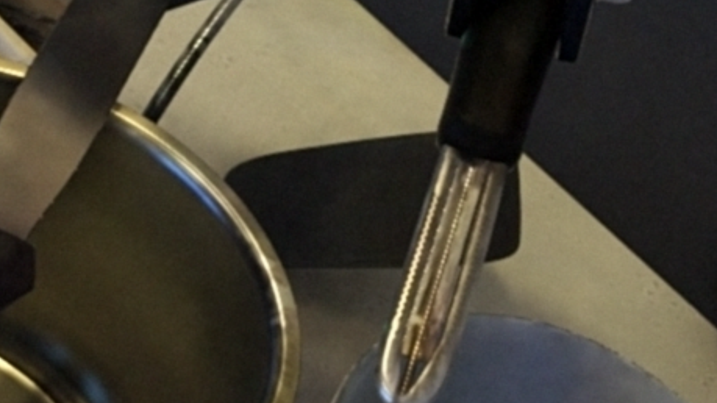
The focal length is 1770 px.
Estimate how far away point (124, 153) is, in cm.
54.4
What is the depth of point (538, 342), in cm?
63.1
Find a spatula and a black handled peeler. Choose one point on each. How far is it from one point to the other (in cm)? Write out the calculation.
Spatula: pixel (58, 83), depth ≈ 53.6 cm
Black handled peeler: pixel (478, 111), depth ≈ 51.7 cm
Offset in the image plane ≈ 12.8 cm
Depth offset = 53.6 - 51.7 = 1.9 cm
Distance = √(offset in the image plane² + depth offset²) = √(12.8² + 1.9²) = 12.9 cm
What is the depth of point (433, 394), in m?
0.47
